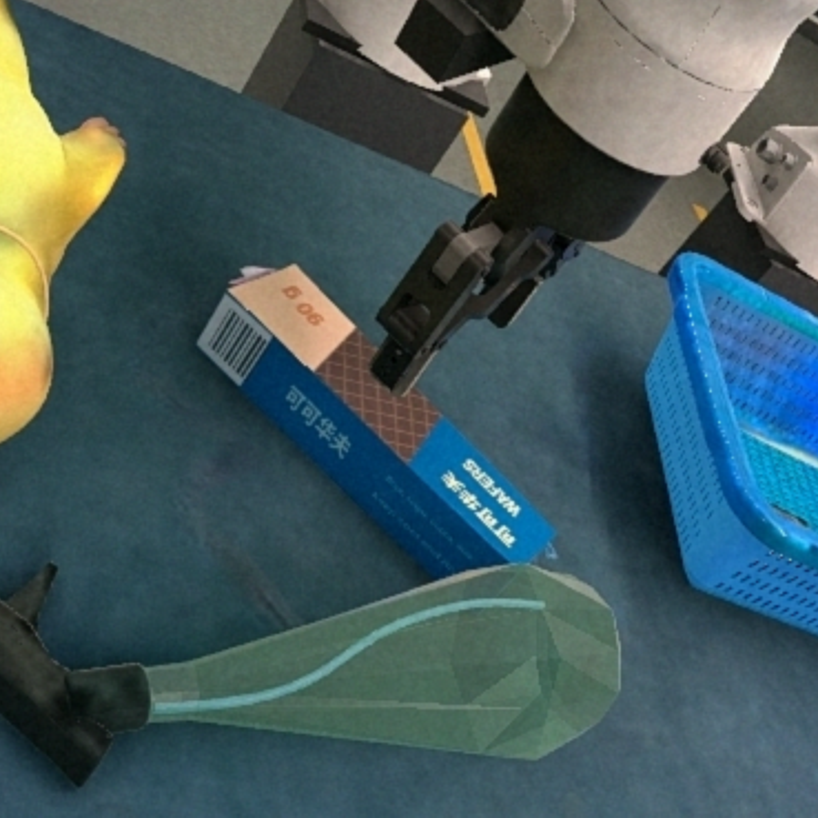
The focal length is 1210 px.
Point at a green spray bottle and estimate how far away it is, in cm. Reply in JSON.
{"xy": [471, 646], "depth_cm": 50.0}
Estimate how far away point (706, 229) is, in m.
1.329
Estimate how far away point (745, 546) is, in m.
0.699
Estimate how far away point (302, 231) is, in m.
0.759
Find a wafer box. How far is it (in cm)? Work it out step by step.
Pixel: (415, 468)
Endpoints: (332, 479), (419, 392)
Apparent size = sqrt((419 - 332)**2 + (479 - 392)**2) = 123 px
True size ~ 6.5 cm
Depth = focal length * true size / apparent size = 1210 * 6.5 / 123 = 63.9 cm
